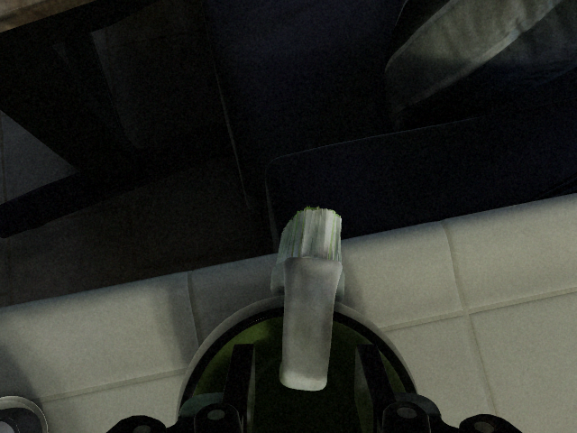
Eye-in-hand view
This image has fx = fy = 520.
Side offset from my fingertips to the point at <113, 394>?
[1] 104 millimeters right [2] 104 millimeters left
[2]
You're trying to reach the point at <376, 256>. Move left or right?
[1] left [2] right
[2]
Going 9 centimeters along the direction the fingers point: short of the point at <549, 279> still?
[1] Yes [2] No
[1]
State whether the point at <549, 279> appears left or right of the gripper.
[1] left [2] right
[2]
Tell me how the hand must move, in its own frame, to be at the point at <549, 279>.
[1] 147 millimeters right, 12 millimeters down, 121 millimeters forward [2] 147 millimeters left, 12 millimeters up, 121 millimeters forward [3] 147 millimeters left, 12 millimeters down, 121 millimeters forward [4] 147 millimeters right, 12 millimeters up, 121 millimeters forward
[1]
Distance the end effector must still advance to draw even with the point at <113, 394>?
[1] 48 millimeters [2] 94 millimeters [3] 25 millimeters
[2]
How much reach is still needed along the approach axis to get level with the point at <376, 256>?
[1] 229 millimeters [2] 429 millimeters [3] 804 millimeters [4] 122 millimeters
[4]
